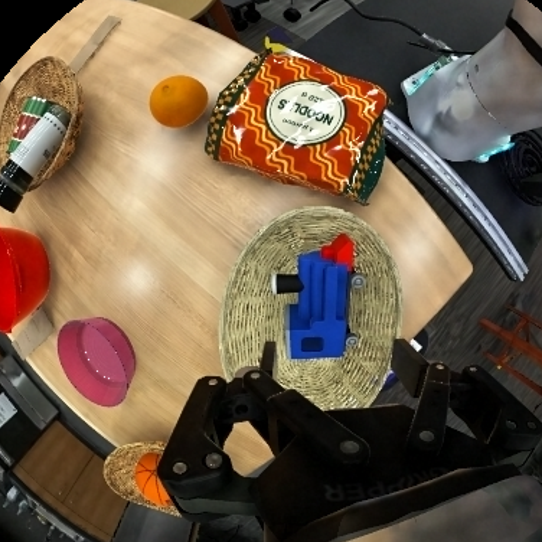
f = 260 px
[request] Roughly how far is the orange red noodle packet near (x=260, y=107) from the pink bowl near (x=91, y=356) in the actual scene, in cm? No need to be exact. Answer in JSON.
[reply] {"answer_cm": 37}
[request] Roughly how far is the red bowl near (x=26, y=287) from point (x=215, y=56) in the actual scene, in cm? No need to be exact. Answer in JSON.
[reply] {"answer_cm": 35}
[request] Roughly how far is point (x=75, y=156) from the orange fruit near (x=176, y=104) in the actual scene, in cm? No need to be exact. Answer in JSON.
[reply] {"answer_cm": 18}
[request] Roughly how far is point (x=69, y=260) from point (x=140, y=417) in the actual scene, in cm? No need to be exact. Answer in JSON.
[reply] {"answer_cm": 24}
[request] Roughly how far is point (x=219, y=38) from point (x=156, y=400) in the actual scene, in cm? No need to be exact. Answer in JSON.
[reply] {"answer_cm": 47}
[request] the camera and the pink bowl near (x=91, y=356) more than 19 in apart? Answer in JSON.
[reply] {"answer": false}
